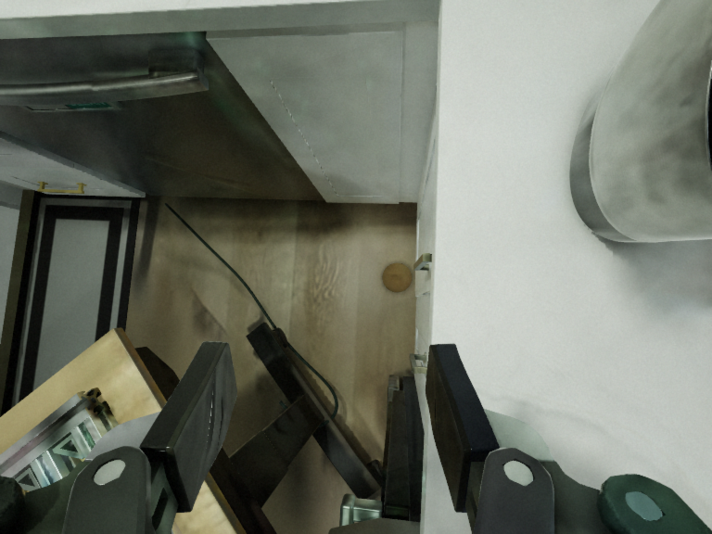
How would the gripper need to translate, in its own coordinates, for its tips to touch point (572, 475) (millimeters)? Digits only. Positive means right and up and forward.
176, -191, 94
Q: how far are the fingertips from point (468, 350) (millimeters)? Digits only.
214
Compute the displacement from the fingertips to point (687, 19) in the end-effector frame. Report lengths in millimeters. Digits only. Use signs: + is right and up and forward.
167, 109, 116
